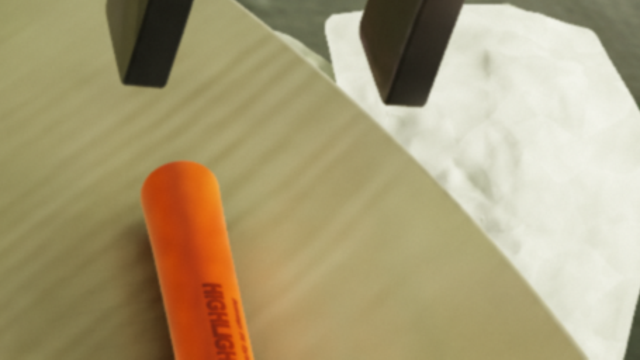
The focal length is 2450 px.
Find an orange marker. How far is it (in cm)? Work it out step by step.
Location: (206, 324)
Endpoints: (157, 271), (231, 256)
Apparent size = √((231 - 157)² + (271 - 256)²) = 76 px
Physical size ≈ 1.7 cm
Distance = focal length × physical size / apparent size = 2450 × 1.7 / 76 = 54.8 cm
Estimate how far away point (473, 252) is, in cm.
59.4
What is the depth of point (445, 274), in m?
0.583
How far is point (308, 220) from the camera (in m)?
0.587
